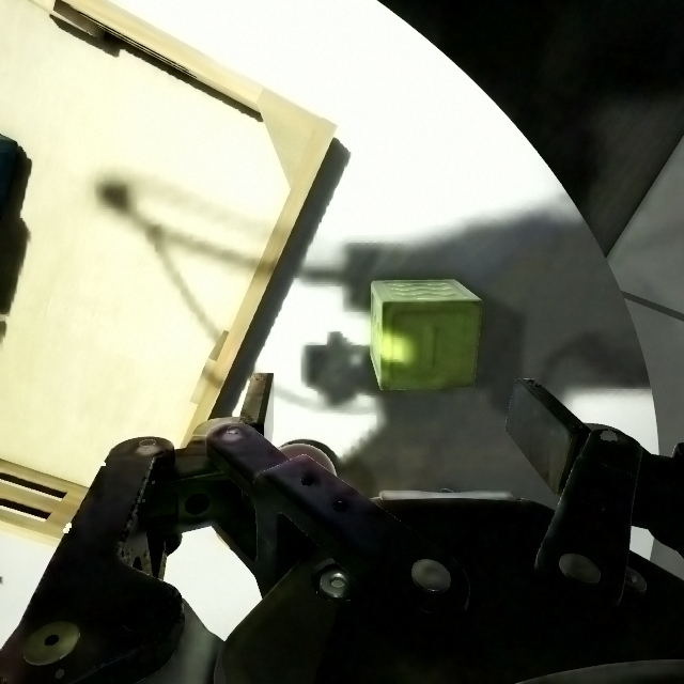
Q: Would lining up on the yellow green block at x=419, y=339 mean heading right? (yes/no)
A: yes
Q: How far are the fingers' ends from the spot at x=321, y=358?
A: ~14.5 centimeters
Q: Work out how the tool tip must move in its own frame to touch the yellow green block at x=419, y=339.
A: right 3.1 centimeters, then down 1.2 centimeters, then forward 8.3 centimeters
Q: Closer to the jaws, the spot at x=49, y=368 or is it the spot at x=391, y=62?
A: the spot at x=391, y=62
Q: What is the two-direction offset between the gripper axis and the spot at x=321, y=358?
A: left 2.3 centimeters, then down 4.4 centimeters
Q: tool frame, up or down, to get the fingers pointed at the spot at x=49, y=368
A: down
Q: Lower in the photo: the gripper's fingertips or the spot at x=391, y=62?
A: the gripper's fingertips
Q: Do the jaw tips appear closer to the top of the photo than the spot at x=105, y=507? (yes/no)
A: yes
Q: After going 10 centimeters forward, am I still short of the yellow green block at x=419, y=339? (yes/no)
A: no
